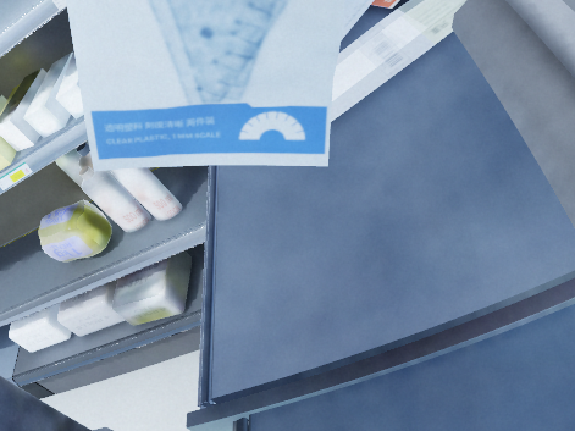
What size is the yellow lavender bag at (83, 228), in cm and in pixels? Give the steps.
True size ≈ 19.0 cm
Endpoints: (40, 243), (108, 220)
Size in the image = sqrt((108 - 40)^2 + (243 - 220)^2) = 72 px
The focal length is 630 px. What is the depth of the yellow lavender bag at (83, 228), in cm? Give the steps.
Depth = focal length * true size / size in the image = 630 * 19.0 / 72 = 166.2 cm
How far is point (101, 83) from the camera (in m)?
0.18
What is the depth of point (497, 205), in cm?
26.5
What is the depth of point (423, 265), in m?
0.27
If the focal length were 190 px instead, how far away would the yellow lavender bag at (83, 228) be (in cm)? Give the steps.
Depth = focal length * true size / size in the image = 190 * 19.0 / 72 = 50.1 cm
